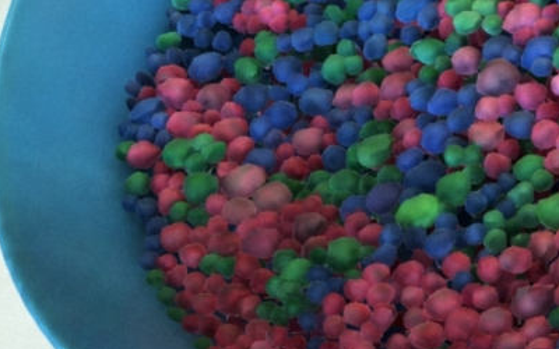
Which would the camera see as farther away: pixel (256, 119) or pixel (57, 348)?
pixel (256, 119)
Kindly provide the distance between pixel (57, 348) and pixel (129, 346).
approx. 14 mm
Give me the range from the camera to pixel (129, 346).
approx. 254 mm
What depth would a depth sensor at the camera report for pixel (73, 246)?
approx. 272 mm
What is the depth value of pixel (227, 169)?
approx. 285 mm
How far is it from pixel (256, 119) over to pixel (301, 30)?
approx. 20 mm
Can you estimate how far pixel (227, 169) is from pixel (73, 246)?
approx. 32 mm
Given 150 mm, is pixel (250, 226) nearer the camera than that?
no
